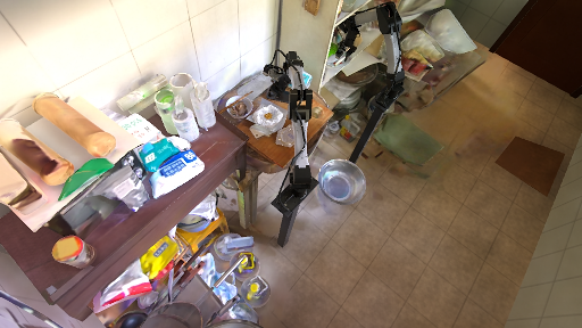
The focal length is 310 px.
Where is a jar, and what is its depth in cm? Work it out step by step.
Pixel: (75, 245)
Edge pixels: (55, 243), (93, 261)
Apparent span = √((93 - 55)² + (261 - 243)²) = 42 px
Actual span ≈ 11.9 cm
Distance from the camera = focal length · actual span / apparent span = 310 · 11.9 / 42 = 87.8 cm
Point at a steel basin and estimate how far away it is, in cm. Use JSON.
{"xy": [346, 183], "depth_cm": 221.4}
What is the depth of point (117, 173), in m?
0.884
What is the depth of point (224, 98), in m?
1.605
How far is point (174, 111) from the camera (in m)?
1.094
